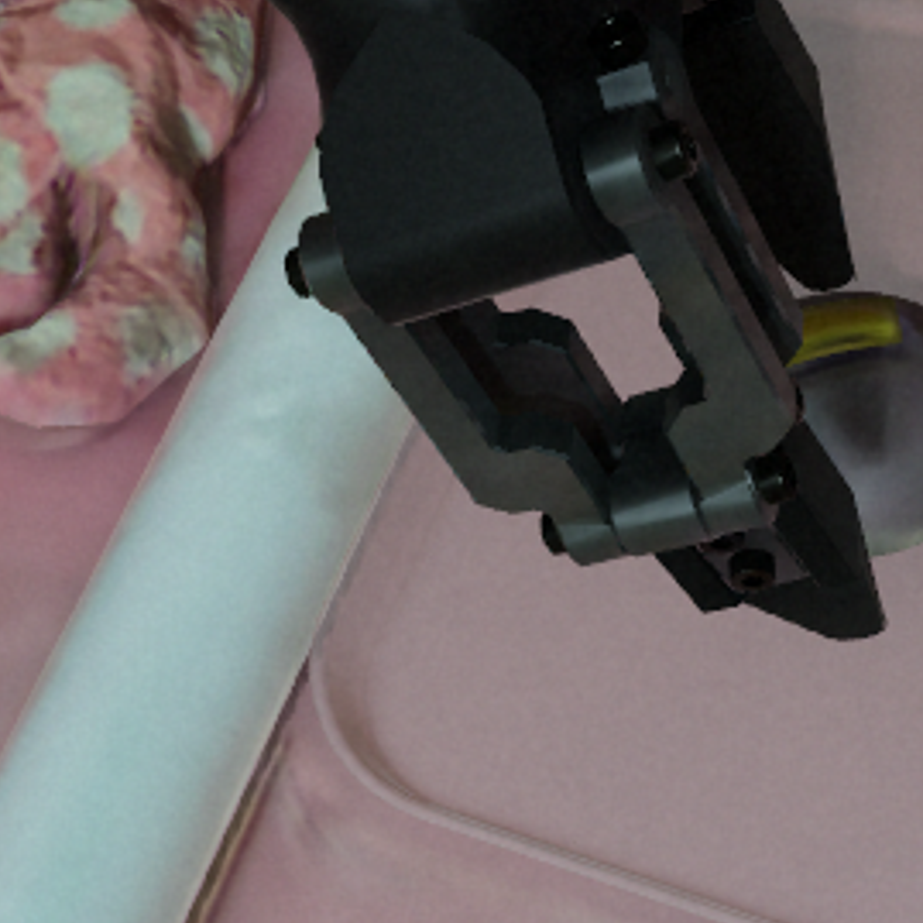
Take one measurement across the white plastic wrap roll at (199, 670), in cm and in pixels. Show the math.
Real size: about 4.5 cm
Edges: (75, 608), (281, 711)
Apparent size = sqrt((281 - 75)^2 + (711 - 608)^2) = 230 px
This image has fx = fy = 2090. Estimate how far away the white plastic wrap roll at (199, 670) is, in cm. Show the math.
Depth = focal length * real size / apparent size = 2090 * 4.5 / 230 = 40.9 cm
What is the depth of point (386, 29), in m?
0.19
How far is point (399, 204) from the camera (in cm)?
19.7
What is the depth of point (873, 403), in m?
0.39
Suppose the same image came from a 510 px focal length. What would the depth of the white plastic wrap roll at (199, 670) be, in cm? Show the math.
Depth = focal length * real size / apparent size = 510 * 4.5 / 230 = 10.0 cm
